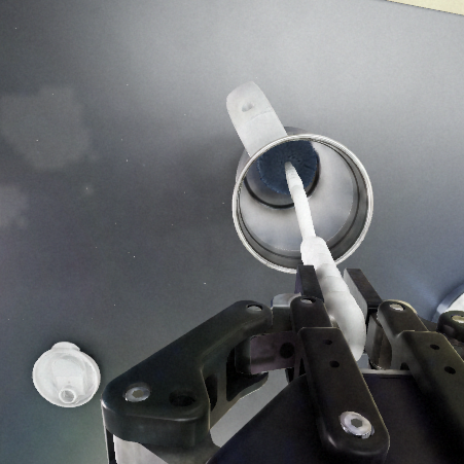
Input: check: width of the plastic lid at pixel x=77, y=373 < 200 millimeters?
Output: Yes
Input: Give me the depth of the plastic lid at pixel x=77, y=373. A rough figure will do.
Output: About 52 centimeters
